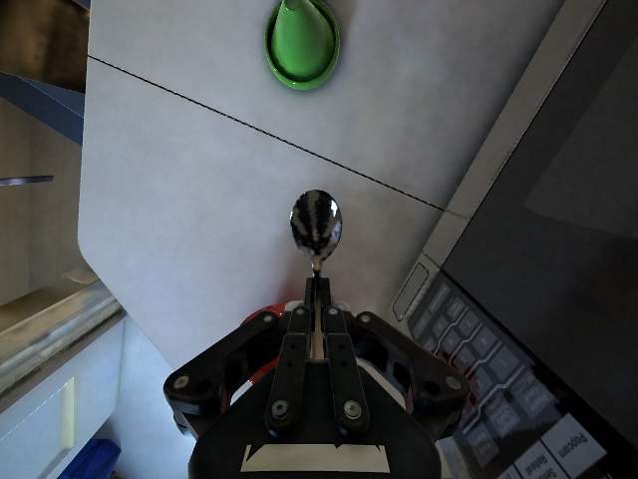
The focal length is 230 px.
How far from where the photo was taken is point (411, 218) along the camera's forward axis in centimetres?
27.3

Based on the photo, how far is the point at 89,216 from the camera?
0.280 m

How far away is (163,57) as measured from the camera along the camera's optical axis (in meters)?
0.225

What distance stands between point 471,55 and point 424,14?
58mm

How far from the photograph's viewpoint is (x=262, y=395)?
0.300 feet

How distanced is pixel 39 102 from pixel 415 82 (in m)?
1.190

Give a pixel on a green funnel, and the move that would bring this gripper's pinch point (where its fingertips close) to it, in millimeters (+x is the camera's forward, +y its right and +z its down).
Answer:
(307, 28), offset (-11, -8, -197)

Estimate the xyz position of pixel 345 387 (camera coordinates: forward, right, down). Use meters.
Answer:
(0.088, 0.010, 0.057)

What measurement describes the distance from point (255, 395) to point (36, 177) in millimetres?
727

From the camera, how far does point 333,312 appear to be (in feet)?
0.439

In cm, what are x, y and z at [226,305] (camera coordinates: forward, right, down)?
(31.9, -12.8, 9.2)

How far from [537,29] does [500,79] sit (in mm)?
46

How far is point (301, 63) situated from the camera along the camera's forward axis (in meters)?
0.201

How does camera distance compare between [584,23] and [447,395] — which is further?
[584,23]

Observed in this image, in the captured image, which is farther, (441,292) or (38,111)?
(38,111)

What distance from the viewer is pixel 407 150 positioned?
0.248 metres

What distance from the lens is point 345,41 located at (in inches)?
8.58

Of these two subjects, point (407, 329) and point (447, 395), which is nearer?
point (447, 395)
